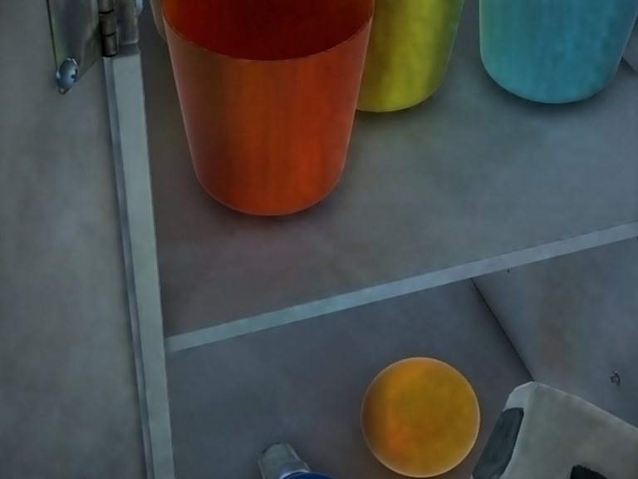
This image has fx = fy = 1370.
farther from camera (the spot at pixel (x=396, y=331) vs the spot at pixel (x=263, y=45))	The spot at pixel (x=396, y=331).
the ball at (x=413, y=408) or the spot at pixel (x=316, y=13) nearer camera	The spot at pixel (x=316, y=13).
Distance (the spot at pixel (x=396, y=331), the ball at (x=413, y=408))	4.8 in.
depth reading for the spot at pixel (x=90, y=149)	16.0 in.
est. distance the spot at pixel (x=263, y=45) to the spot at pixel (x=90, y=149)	6.0 in.
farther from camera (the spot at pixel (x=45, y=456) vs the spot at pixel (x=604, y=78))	The spot at pixel (x=604, y=78).
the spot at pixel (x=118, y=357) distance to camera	18.6 in.
